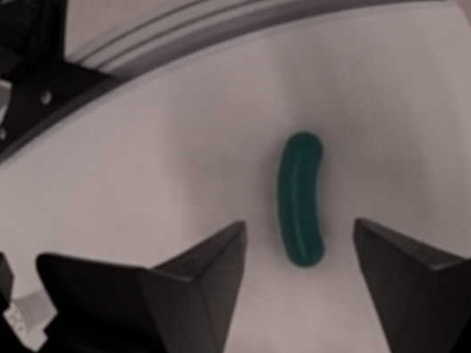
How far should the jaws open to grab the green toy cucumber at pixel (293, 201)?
2.2 cm
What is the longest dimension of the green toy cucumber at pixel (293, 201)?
7.2 cm
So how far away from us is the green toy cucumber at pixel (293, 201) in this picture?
13.2 cm
